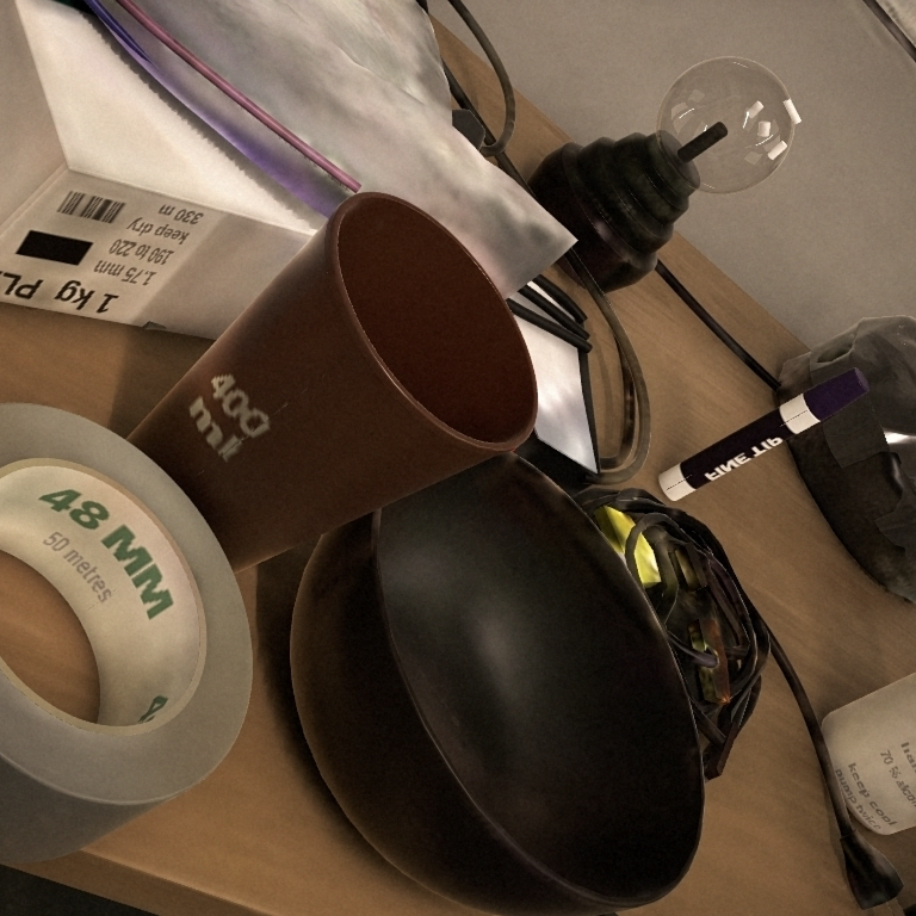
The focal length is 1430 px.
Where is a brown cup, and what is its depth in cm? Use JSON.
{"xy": [389, 389], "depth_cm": 37.7}
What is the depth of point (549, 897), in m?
0.432
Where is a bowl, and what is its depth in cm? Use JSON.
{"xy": [481, 771], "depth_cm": 53.6}
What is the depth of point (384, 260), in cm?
44.5
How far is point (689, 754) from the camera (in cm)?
52.4
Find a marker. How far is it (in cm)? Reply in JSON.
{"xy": [705, 464], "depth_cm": 77.1}
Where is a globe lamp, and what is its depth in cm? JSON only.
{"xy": [742, 129], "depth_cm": 77.1}
